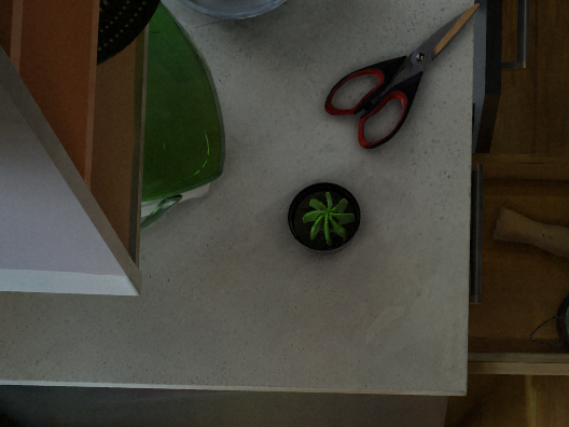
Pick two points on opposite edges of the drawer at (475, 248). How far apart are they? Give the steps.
Actual span ≈ 17.1 cm
Opposite edges: (475, 303), (477, 162)
Span in pixels = √((477 − 475)² + (303 − 162)²) = 141 px
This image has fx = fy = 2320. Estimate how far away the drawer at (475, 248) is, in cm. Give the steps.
Depth = focal length × actual span / span in pixels = 2320 × 17.1 / 141 = 281.4 cm
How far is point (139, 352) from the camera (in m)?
2.67
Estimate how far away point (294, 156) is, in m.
2.71
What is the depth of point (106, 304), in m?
2.68
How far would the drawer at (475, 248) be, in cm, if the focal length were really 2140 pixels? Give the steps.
Depth = focal length × actual span / span in pixels = 2140 × 17.1 / 141 = 259.5 cm
